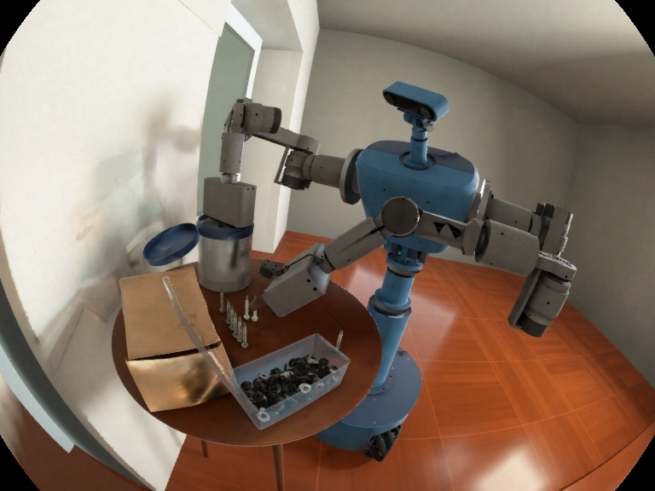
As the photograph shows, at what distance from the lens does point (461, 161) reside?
559 mm

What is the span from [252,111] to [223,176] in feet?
0.475

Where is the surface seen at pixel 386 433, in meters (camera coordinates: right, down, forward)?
(0.231, 0.733, 0.814)

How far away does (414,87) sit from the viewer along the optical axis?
444mm

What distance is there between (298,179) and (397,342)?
669mm

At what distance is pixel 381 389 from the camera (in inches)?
37.25

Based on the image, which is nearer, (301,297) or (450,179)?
(301,297)

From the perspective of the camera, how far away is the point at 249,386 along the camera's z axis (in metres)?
0.313

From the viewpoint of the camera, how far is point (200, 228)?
51.1 cm

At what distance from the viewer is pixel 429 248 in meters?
0.666

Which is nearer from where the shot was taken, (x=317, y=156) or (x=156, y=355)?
(x=156, y=355)

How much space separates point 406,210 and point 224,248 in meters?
0.373

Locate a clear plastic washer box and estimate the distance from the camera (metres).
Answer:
(286, 353), 0.374 metres

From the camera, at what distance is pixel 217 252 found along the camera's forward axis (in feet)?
1.712

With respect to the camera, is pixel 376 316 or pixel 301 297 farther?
pixel 376 316

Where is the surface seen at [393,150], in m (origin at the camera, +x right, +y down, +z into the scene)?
(0.169, -0.243, 0.623)

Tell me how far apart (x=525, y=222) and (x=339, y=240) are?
18.20 inches

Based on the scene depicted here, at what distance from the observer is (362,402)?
2.890 ft
